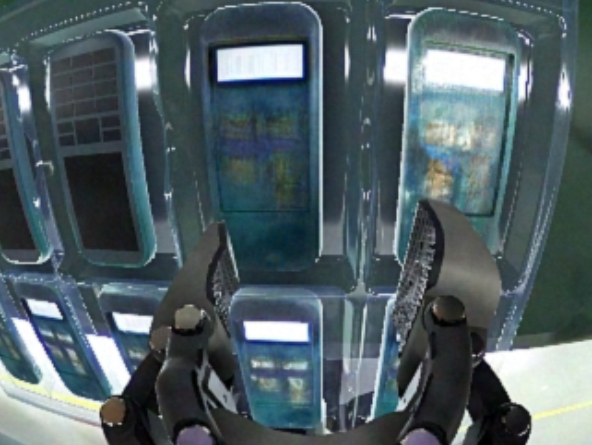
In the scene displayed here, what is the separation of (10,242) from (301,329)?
20.5 centimetres

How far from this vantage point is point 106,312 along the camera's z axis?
201 millimetres

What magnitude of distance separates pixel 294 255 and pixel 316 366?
0.260ft

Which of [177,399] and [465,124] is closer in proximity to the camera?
[177,399]

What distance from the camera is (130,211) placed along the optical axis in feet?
0.561

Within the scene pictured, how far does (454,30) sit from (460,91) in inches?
1.08

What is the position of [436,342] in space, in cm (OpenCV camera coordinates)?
(3.1, 2.6, 7.0)

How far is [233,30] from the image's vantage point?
0.434 feet

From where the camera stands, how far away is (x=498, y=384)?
0.247 ft

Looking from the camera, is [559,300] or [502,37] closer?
[502,37]

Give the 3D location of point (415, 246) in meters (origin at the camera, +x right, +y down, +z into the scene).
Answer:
(0.035, 0.007, 0.100)

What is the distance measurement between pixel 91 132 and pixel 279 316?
14.0 centimetres

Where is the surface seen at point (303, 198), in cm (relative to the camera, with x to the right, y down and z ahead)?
(0.3, -1.1, 16.3)

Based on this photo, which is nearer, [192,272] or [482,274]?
[482,274]

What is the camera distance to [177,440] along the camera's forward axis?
0.181 feet

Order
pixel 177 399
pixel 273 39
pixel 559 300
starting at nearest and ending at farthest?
1. pixel 177 399
2. pixel 273 39
3. pixel 559 300

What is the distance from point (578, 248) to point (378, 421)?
197 mm

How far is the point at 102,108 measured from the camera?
14.9 cm

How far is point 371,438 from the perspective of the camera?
6.0 centimetres

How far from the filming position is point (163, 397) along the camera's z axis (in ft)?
0.202

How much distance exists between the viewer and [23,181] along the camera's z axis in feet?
0.556

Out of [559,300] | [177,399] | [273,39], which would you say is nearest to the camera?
[177,399]

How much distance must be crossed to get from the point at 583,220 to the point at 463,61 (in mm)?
128
